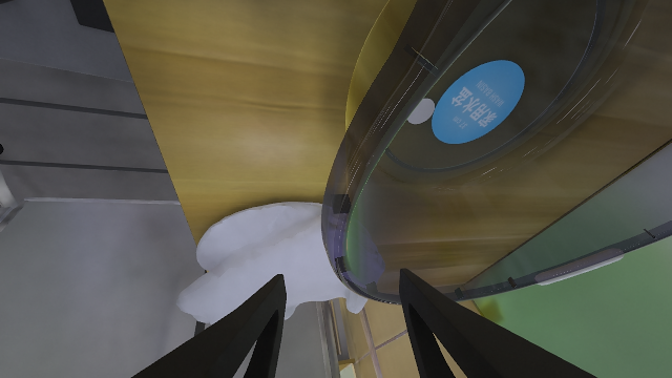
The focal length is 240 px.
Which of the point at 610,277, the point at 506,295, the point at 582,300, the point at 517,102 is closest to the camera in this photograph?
the point at 517,102

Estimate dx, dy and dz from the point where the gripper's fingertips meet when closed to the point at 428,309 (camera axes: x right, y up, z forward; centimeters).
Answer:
(2.7, 0.5, -3.5)

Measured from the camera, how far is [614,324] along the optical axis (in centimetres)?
47.6

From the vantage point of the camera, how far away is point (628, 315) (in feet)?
1.501

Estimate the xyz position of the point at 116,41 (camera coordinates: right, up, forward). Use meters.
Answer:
(-0.545, 0.366, 0.599)

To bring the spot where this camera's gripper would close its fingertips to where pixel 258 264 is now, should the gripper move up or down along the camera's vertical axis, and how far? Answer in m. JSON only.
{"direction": "down", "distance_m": 0.055}

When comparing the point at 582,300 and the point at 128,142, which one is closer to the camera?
the point at 582,300

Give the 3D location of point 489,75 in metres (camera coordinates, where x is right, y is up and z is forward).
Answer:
(0.154, 0.114, 0.242)

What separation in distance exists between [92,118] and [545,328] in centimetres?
156.9

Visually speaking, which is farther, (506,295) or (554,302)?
(506,295)

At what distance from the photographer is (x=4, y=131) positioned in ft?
2.885

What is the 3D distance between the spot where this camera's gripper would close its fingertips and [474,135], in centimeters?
27.6

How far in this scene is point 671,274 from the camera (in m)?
0.406

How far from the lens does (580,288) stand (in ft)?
1.706

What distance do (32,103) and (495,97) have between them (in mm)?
1130

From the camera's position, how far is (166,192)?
1.222 meters

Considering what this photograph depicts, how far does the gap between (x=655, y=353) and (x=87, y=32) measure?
1.349m

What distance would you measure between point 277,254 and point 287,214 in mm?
53

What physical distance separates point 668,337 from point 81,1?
1321 mm

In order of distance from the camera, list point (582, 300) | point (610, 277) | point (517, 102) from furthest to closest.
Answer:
point (582, 300), point (610, 277), point (517, 102)

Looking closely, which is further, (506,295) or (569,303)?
(506,295)

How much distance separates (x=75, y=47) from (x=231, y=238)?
701 mm

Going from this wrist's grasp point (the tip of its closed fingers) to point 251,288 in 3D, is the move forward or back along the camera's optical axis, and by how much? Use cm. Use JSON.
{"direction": "forward", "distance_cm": 21.5}

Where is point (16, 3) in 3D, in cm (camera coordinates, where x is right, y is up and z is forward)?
(-69.1, 40.0, 52.2)

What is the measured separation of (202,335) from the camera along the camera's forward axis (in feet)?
0.207

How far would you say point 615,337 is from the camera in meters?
0.477

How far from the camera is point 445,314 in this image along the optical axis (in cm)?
6.8
